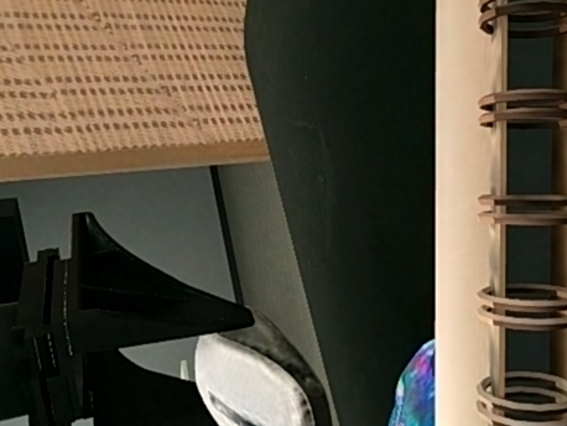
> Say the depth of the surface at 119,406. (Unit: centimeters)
about 34.0 cm
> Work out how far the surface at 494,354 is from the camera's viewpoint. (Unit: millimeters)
about 52 mm
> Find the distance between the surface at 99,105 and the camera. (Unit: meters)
about 0.937 m
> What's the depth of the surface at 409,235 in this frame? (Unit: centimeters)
about 40.1 cm
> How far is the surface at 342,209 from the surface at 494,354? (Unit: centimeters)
about 48.6 cm
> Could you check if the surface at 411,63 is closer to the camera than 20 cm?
no
